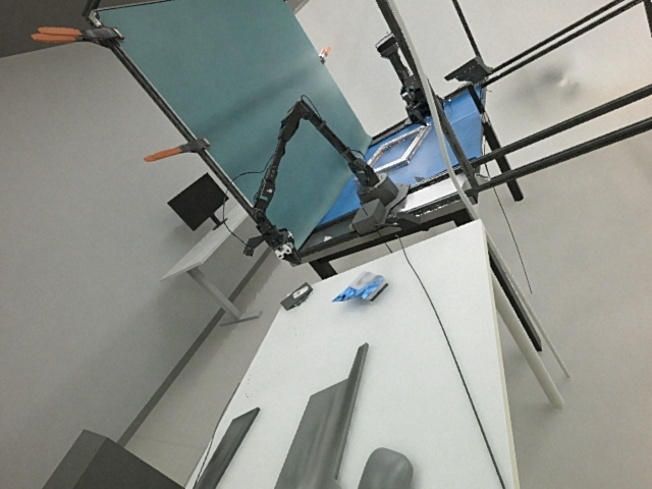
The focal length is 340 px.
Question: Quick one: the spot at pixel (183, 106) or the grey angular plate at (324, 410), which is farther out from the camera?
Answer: The spot at pixel (183, 106)

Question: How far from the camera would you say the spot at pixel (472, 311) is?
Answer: Approximately 24.7 in

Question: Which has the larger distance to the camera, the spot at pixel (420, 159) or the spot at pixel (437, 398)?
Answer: The spot at pixel (420, 159)

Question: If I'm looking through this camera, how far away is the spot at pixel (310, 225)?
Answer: Approximately 57.2 in

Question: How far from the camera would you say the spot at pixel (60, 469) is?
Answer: Approximately 29.8 in

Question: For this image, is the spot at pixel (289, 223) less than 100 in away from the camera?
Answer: Yes

